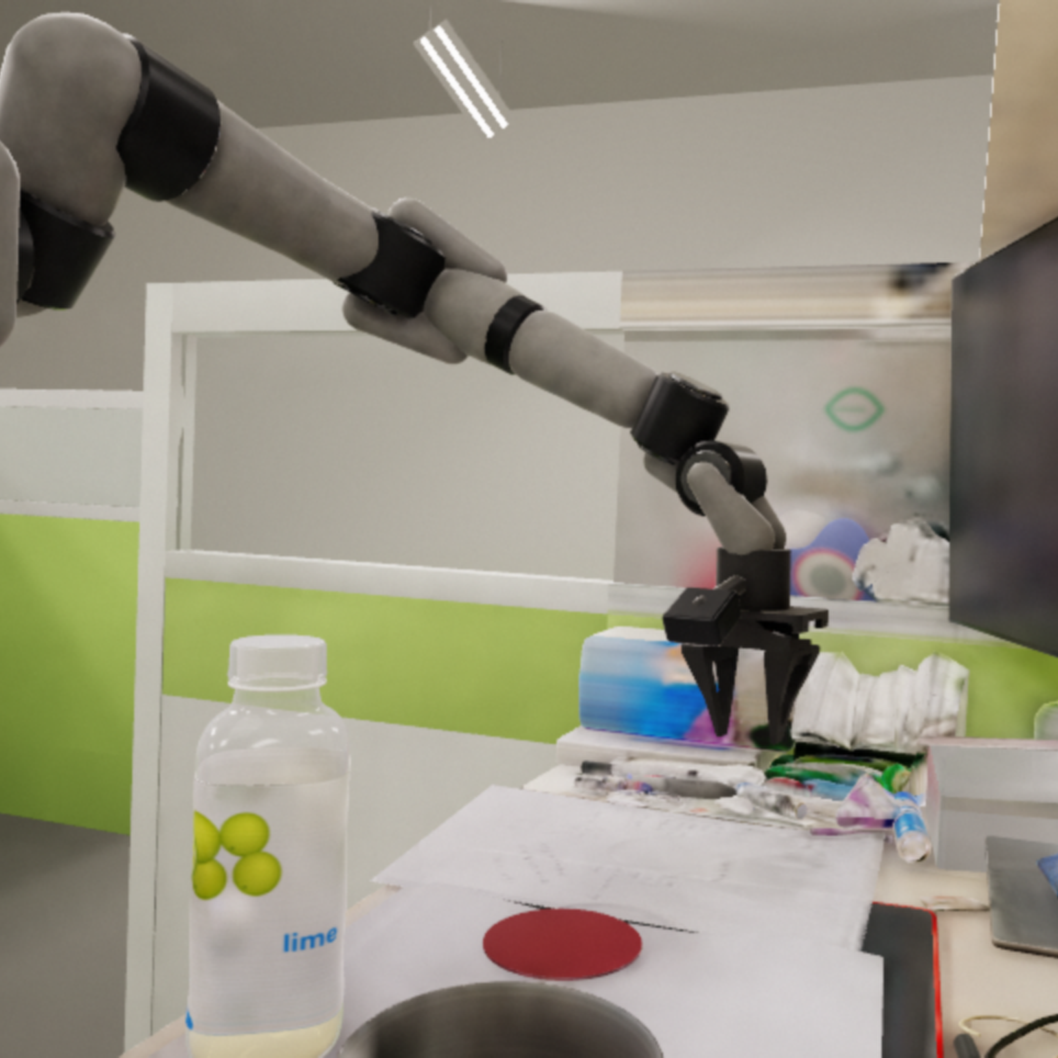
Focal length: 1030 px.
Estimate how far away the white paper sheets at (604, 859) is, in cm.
71.2
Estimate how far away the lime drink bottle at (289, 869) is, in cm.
41.1
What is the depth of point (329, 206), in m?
0.785
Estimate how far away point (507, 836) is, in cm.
74.2
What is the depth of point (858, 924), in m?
0.609
